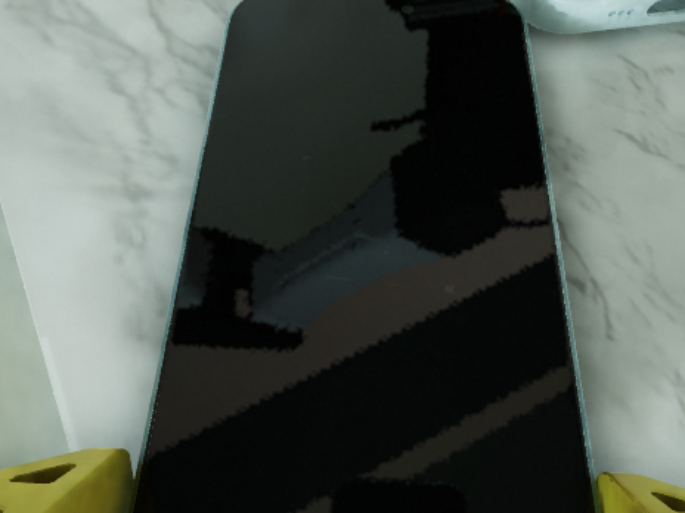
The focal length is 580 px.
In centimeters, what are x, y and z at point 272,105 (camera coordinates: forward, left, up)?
(12.4, 1.5, 3.3)

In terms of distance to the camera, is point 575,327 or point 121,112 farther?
point 121,112

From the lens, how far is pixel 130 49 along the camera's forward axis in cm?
14.7

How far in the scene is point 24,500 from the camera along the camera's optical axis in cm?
7.2

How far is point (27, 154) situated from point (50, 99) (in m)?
0.016

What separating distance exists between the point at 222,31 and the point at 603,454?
0.429 feet

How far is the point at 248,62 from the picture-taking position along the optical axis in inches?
5.13

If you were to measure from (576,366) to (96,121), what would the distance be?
4.60 inches

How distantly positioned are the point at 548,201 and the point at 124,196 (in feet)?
0.294

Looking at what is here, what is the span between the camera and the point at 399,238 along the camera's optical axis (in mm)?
109

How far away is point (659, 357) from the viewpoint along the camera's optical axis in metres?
0.112

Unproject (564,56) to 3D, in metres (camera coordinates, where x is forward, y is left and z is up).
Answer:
(0.146, -0.057, 0.051)

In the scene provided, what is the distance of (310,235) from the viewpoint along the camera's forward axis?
0.359 feet

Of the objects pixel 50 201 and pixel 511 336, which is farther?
pixel 50 201

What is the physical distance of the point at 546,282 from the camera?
0.103 m

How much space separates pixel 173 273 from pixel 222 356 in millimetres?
29

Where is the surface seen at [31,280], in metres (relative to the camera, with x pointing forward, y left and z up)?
(0.121, 0.063, -0.005)

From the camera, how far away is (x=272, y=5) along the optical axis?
0.455 feet

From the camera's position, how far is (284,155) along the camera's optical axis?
11.8 centimetres

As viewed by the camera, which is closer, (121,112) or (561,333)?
(561,333)

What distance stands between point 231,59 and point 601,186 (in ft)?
0.290
